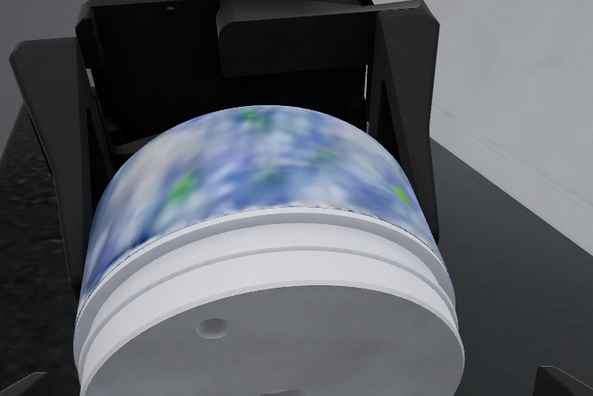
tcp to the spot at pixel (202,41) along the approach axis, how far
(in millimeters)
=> Looks like 129 mm.
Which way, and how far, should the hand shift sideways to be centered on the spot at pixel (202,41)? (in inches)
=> 1.3 in to the left.
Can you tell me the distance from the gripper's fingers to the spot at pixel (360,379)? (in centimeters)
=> 2.0 cm from the fingertips.
